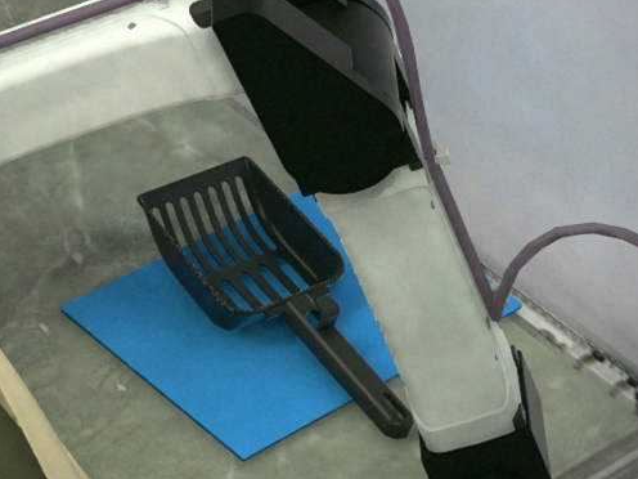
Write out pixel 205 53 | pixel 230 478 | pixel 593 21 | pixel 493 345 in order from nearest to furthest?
pixel 205 53 → pixel 493 345 → pixel 230 478 → pixel 593 21

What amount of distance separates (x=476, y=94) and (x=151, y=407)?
1.128ft

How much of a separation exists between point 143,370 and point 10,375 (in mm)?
199

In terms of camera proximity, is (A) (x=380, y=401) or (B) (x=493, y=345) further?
(A) (x=380, y=401)

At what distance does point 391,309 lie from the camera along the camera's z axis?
5.523 feet

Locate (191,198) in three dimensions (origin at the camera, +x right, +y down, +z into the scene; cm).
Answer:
(-8.1, -2.6, 205.9)

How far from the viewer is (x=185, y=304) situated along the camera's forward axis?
2.03 metres

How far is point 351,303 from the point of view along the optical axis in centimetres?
206.2

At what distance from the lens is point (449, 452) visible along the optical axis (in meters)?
1.74

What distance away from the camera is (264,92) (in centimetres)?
156.3

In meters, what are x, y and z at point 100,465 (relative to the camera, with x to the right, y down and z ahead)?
(-0.128, 0.133, 1.907)

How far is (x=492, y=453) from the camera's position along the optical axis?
5.699 feet

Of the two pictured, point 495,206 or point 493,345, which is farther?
point 495,206

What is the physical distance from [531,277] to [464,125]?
111 millimetres

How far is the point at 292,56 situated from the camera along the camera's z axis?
1551 mm

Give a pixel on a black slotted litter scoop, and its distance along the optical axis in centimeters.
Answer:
(268, 196), 208.3 centimeters

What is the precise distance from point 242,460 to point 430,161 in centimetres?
34.7

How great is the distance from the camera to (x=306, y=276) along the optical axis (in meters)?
2.07
